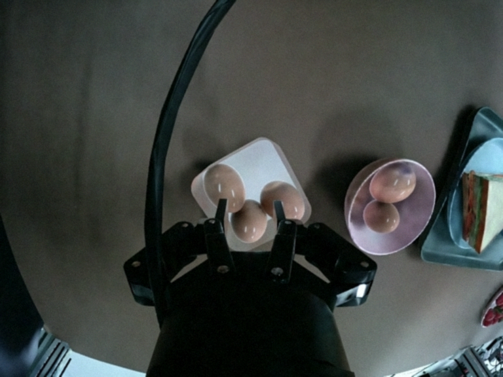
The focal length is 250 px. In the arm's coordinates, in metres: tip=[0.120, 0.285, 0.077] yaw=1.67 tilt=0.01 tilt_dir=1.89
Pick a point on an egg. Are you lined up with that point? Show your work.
Egg: at (248, 220)
Going straight down, the gripper lands at: (250, 188)
Gap right in the image ≈ -0.002 m
Gap up in the image ≈ -0.023 m
Image right, in the arm's axes = (cos(yaw), sin(yaw)) = (cos(1.67), sin(1.67)) = (-0.099, 0.995)
Image up, in the arm's axes = (-sin(yaw), cos(yaw)) = (-0.995, -0.099)
Move = gap right · image right + gap up · image up = -0.002 · (-0.099, 0.995) + (-0.023) · (-0.995, -0.099) = (0.023, 0.000) m
Target = tip + move = (0.120, 0.285) + (0.023, 0.000) = (0.143, 0.285) m
Distance to move = √(0.023² + 0.000²) = 0.023 m
Lined up (within 0.02 m)? 0.023 ≥ 0.02, so no
